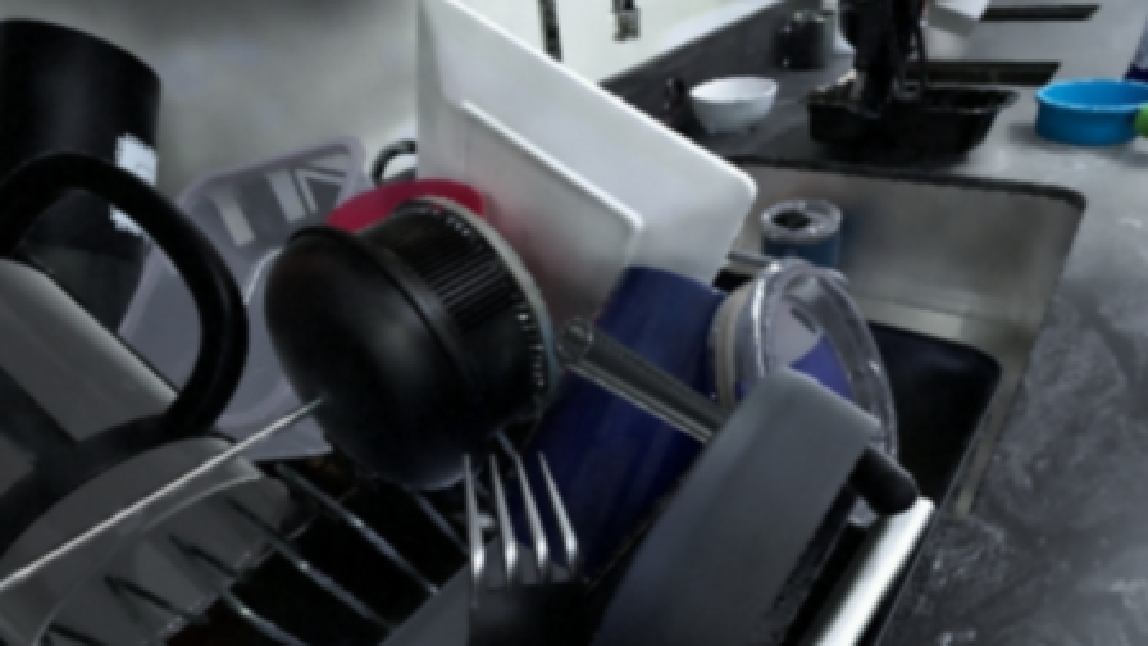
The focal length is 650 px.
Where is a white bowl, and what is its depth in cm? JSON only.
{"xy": [731, 114], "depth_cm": 86.7}
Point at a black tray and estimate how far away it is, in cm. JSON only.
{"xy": [949, 129], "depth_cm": 70.2}
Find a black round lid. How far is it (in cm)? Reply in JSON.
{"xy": [388, 326], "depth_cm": 18.8}
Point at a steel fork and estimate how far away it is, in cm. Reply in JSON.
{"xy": [524, 626], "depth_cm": 13.5}
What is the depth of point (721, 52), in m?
0.991
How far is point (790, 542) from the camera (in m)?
0.103
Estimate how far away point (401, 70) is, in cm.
58.7
